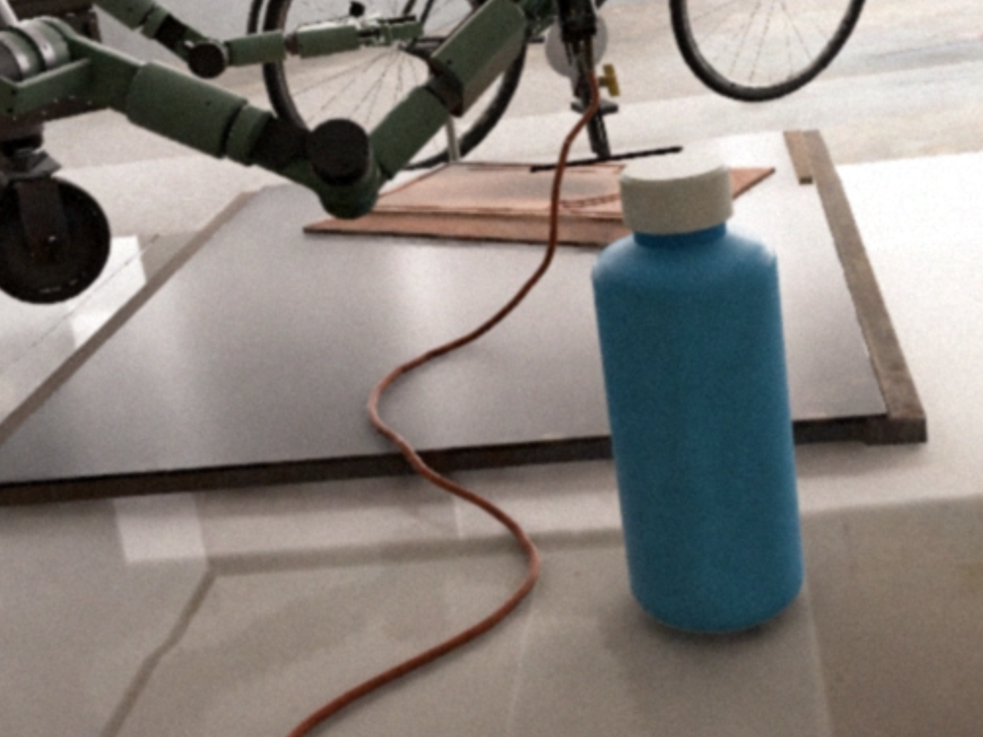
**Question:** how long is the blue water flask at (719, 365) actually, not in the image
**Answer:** 24.8 cm

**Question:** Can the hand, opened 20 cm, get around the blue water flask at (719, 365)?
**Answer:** yes

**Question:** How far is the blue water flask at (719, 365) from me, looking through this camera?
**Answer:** 85.5 cm

